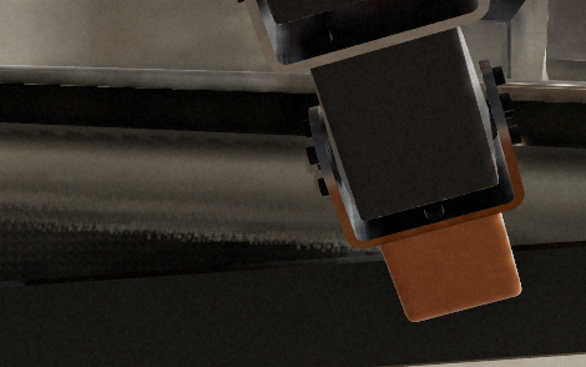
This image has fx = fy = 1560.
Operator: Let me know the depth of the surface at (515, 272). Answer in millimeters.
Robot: That's 323 mm.
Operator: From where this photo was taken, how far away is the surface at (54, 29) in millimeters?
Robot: I'd estimate 679 mm.
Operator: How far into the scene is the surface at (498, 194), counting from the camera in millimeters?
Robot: About 309 mm from the camera.
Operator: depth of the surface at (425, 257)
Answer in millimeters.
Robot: Maybe 316 mm.
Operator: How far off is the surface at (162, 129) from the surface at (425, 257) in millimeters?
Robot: 217 mm
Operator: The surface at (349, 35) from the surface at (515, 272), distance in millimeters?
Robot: My estimate is 69 mm.
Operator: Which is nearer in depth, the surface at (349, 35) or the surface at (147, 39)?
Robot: The closer one is the surface at (349, 35).
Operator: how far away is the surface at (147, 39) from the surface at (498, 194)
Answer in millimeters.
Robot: approx 358 mm
